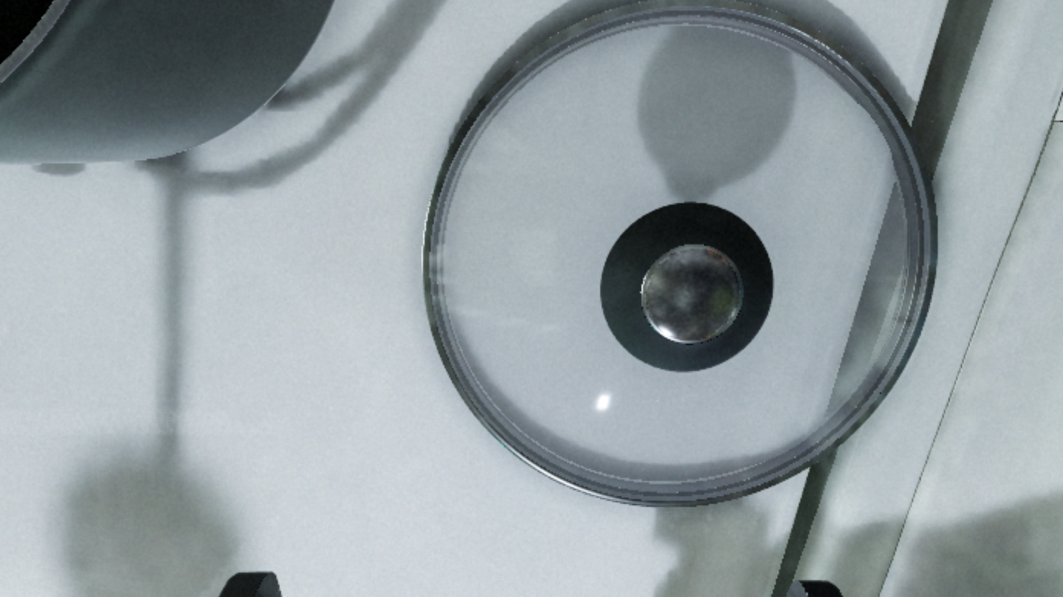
**Question:** Could you estimate how far the clear glass lid at (736, 226) is from the camera?
**Answer:** ~190 millimetres.

**Question:** What's the minimum gripper opening that fits around the clear glass lid at (736, 226)?
**Answer:** ~189 millimetres.

